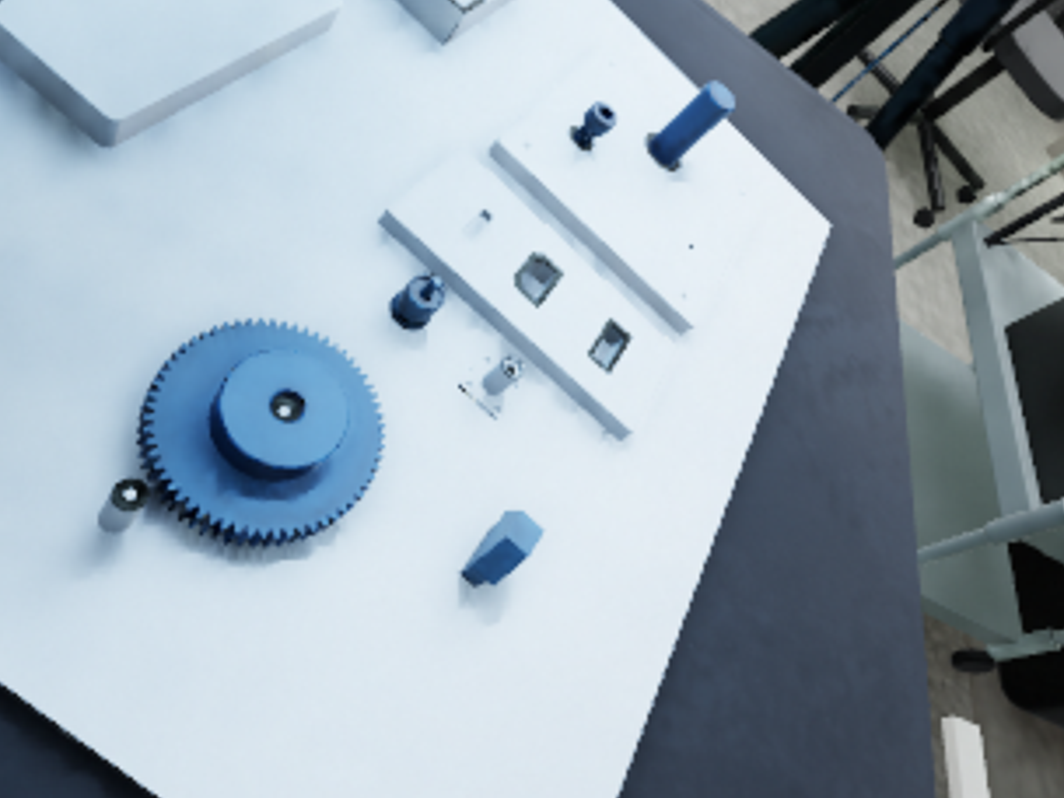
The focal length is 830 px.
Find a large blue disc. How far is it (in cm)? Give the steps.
Position in the image: (194, 393)
Edges: (177, 350), (342, 516)
Size in the image = √((342 - 177)² + (516 - 350)²) = 234 px
Real size ≈ 6.1 cm
Distance from the camera = focal length × real size / size in the image = 830 × 6.1 / 234 = 21.6 cm
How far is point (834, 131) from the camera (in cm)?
55.1
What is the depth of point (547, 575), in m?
0.26
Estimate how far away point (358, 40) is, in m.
0.32
